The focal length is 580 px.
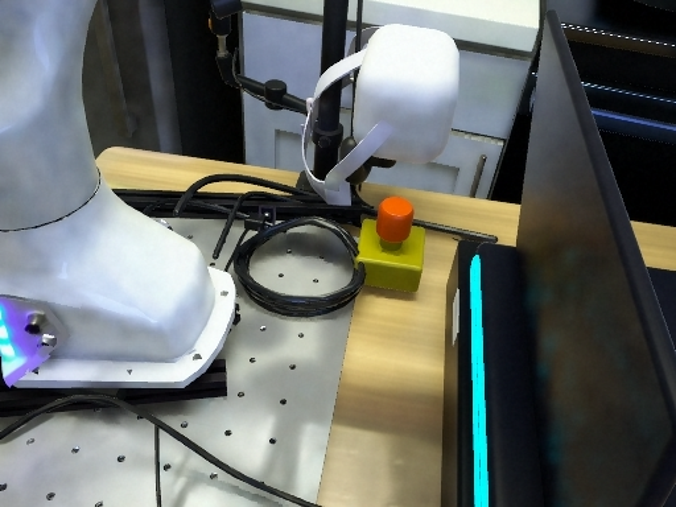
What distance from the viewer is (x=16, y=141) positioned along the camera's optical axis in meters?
0.378

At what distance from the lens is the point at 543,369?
0.386 metres

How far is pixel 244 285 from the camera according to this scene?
2.008ft

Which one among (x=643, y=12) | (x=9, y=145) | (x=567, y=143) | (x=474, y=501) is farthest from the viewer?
(x=643, y=12)

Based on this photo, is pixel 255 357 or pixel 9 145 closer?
pixel 9 145

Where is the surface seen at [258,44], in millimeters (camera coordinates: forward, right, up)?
(1087, -151, 395)

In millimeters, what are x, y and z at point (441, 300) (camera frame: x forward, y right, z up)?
(655, 118, -53)

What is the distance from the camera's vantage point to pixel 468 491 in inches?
16.32

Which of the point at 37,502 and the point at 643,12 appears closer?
the point at 37,502

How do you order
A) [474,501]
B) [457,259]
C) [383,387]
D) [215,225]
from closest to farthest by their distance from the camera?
1. [474,501]
2. [383,387]
3. [457,259]
4. [215,225]

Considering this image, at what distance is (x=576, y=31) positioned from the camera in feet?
3.065

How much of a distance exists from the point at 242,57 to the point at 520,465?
3.166 ft

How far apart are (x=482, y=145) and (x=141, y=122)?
634 mm

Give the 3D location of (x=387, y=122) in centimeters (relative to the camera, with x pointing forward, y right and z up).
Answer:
(56.6, 4.9, 12.9)

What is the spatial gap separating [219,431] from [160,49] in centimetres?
72.6

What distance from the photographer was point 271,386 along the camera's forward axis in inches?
21.38

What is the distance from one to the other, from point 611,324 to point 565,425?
10.5cm

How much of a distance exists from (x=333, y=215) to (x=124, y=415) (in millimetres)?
342

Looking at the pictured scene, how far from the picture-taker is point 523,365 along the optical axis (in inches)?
17.81

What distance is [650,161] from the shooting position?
102.1 cm

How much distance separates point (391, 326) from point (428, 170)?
24.53 inches

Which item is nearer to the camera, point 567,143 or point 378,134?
point 567,143

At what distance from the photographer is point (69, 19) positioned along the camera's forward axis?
14.49 inches
